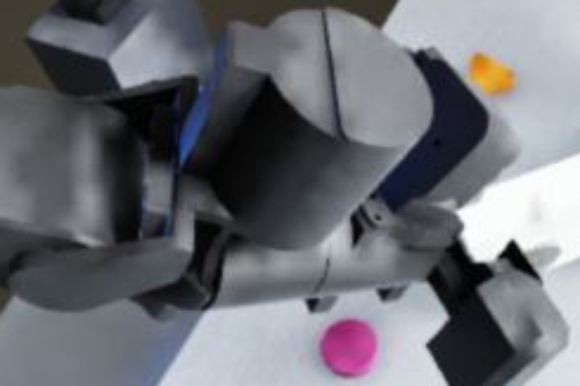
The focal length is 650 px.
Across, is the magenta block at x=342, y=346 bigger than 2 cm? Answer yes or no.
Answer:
yes
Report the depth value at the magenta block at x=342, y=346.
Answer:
37.3 cm
